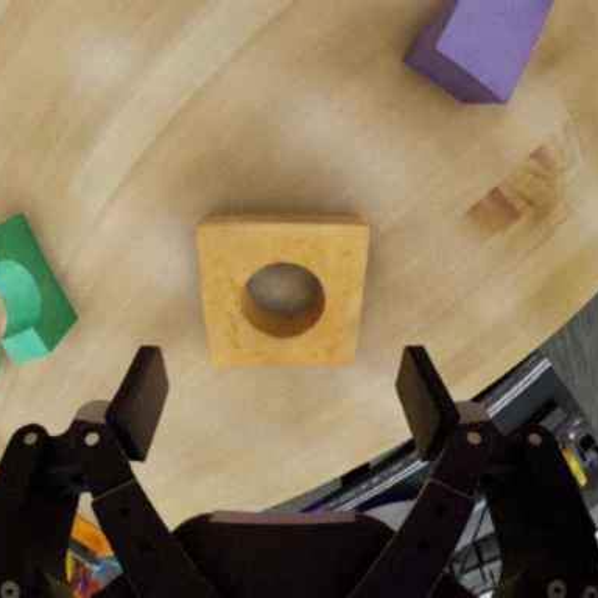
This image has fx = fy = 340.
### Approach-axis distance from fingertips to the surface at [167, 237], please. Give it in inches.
Approximately 2.0 in

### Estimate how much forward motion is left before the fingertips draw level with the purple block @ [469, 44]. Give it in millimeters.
Approximately 12 mm

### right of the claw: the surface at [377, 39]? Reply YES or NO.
YES

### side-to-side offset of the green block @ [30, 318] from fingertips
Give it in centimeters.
Left 13.9 cm

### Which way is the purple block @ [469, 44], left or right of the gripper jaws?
Right

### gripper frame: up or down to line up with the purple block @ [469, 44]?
Up

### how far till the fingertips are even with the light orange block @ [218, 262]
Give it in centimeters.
Approximately 2.9 cm

